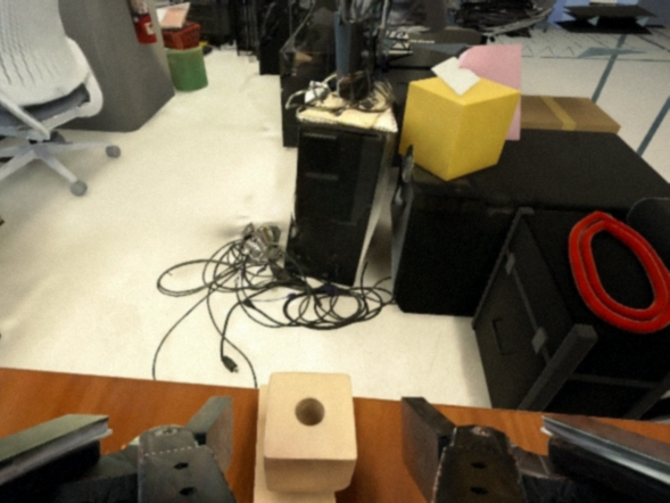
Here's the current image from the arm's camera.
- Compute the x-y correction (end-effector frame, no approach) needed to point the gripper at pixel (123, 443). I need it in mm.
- Just 81 mm left and 18 mm down.
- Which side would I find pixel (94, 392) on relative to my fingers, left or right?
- Left for pixel (94, 392).
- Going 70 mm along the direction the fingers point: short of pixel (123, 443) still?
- no
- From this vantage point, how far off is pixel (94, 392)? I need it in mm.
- It's roughly 186 mm from the lens.
